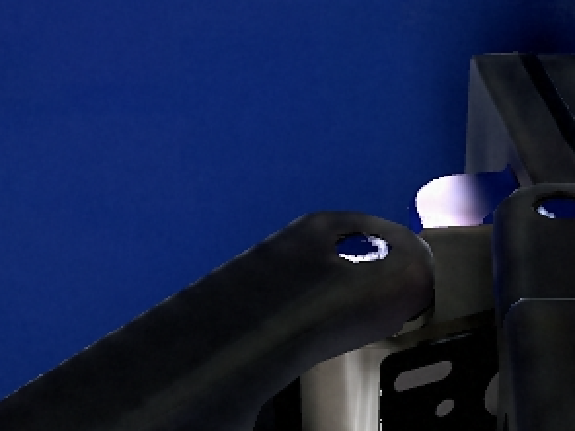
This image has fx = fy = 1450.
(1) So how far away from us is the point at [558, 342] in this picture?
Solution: From the viewpoint of this photo, the point at [558, 342] is 4.0 inches away.
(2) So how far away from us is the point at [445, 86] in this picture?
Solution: From the viewpoint of this photo, the point at [445, 86] is 7.0 inches away.
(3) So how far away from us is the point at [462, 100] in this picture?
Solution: From the viewpoint of this photo, the point at [462, 100] is 7.0 inches away.
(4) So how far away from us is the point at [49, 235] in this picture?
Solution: From the viewpoint of this photo, the point at [49, 235] is 7.1 inches away.
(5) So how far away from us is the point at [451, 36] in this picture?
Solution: From the viewpoint of this photo, the point at [451, 36] is 7.0 inches away.
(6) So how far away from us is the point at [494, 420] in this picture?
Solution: From the viewpoint of this photo, the point at [494, 420] is 5.0 inches away.
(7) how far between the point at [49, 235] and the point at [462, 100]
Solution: The straight-line distance between the point at [49, 235] and the point at [462, 100] is 2.1 inches.
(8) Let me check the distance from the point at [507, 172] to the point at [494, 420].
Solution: The point at [507, 172] and the point at [494, 420] sit about 1.2 inches from each other.
